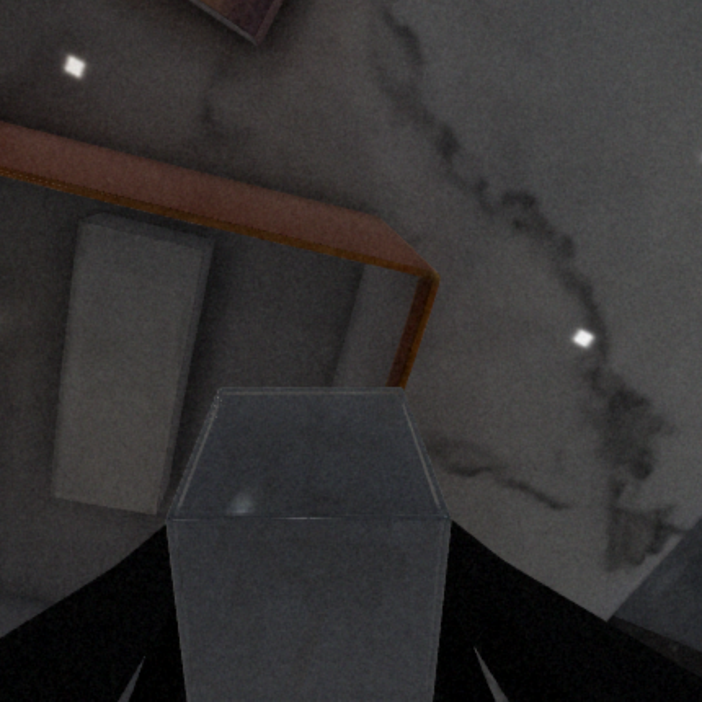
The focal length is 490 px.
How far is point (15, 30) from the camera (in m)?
0.213
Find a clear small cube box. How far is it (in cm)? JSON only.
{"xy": [293, 611], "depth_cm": 7.9}
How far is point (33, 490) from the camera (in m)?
0.284
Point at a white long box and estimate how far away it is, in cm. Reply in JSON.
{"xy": [119, 422], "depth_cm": 24.1}
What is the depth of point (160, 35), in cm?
21.5
